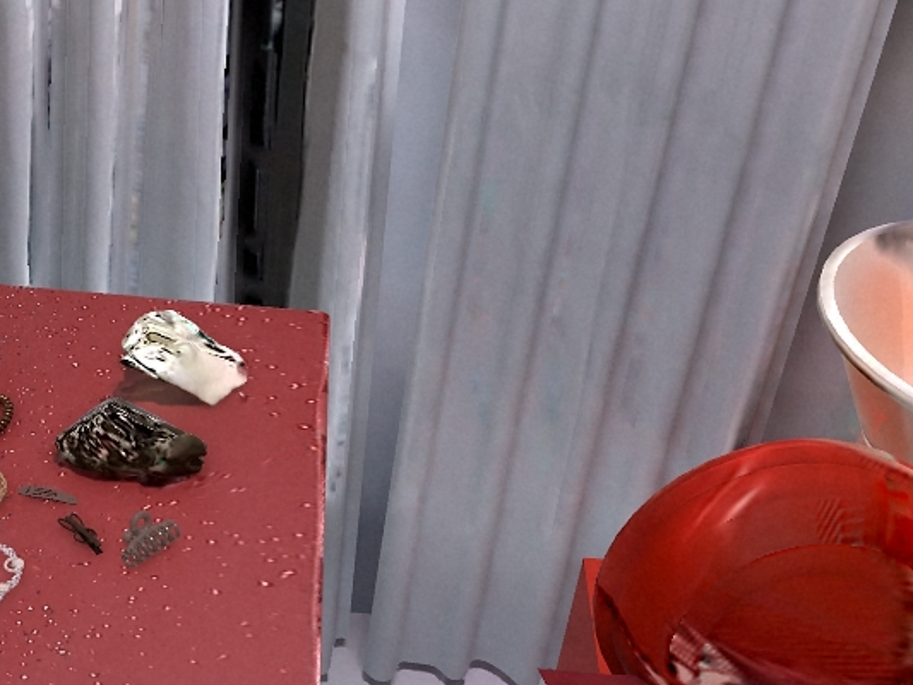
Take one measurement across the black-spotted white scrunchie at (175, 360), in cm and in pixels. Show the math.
True size ~ 12.1 cm
Edge pixels: (130, 328), (242, 385)
Size in the image = sqrt((242 - 130)**2 + (385 - 328)**2) = 126 px
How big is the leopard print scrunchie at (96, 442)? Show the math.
True size ~ 12.0 cm
Edge pixels: (72, 426), (203, 461)
Size in the image = sqrt((203 - 72)**2 + (461 - 426)**2) = 136 px
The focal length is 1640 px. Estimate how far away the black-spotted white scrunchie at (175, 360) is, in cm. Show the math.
Distance = focal length * true size / size in the image = 1640 * 12.1 / 126 = 157.5 cm
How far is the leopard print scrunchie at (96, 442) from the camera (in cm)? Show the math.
Distance = focal length * true size / size in the image = 1640 * 12.0 / 136 = 144.7 cm
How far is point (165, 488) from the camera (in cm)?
144.2
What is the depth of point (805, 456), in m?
1.589
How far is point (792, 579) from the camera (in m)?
1.562
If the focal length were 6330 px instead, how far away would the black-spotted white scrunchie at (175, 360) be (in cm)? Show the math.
Distance = focal length * true size / size in the image = 6330 * 12.1 / 126 = 607.9 cm
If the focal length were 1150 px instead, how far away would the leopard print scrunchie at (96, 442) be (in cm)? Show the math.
Distance = focal length * true size / size in the image = 1150 * 12.0 / 136 = 101.5 cm
